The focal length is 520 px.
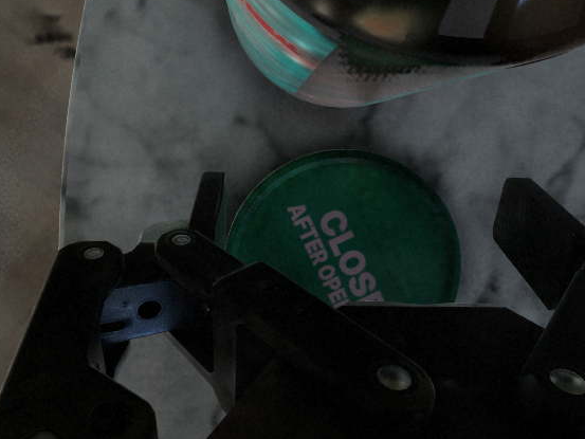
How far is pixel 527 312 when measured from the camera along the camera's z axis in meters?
0.210

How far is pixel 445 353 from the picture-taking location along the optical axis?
9.2 cm

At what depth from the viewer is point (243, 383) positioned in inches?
4.15

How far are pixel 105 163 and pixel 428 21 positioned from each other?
151 millimetres

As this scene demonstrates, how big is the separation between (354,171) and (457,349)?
0.104 metres

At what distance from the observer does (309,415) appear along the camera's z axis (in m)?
0.079

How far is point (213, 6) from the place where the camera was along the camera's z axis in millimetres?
182

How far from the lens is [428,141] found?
19.6 centimetres

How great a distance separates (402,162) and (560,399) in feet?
0.420

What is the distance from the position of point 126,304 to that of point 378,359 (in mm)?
57

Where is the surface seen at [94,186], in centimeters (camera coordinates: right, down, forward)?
(-7.5, -1.2, 18.9)

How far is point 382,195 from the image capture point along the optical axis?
7.56 inches

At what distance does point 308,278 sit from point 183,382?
0.214 feet

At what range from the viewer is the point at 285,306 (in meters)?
0.090

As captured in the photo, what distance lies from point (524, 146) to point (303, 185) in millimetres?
83

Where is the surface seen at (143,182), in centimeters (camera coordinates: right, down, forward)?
(-5.6, -1.4, 19.0)

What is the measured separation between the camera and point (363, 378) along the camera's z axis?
78mm

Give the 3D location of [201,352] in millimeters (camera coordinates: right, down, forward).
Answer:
(-21, 30, 116)
